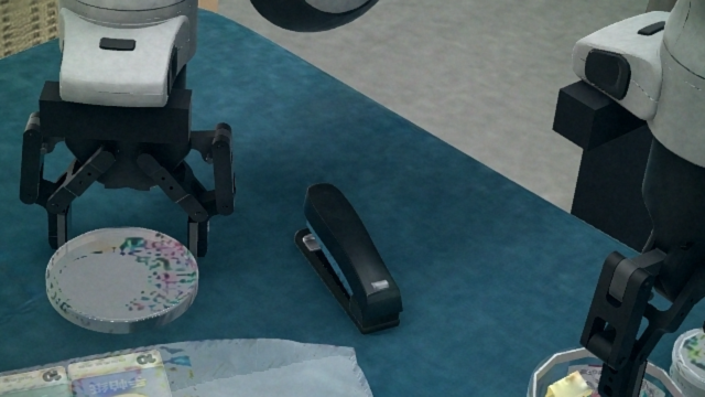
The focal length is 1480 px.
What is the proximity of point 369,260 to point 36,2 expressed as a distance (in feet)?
2.85

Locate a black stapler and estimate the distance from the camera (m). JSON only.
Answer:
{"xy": [349, 239], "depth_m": 1.020}

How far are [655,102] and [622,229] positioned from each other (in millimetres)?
609

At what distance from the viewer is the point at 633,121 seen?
30.80 inches

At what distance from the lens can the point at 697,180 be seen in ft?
2.38

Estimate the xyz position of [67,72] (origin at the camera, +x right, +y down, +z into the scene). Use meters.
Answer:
(-0.168, -0.075, 0.874)

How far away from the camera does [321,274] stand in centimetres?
105.1

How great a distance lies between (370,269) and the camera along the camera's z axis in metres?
1.01

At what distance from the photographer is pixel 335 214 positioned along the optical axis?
40.87 inches

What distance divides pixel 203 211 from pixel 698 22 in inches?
16.75

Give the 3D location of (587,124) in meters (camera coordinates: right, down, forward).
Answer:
(0.121, -0.038, 0.759)

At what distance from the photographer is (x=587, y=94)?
764 mm

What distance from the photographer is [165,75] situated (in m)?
0.88

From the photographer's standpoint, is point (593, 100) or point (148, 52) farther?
point (148, 52)

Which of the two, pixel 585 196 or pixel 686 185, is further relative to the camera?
pixel 585 196

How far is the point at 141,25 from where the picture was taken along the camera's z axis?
0.90 meters

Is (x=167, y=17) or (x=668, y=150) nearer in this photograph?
(x=668, y=150)

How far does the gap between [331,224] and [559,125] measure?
0.29 metres
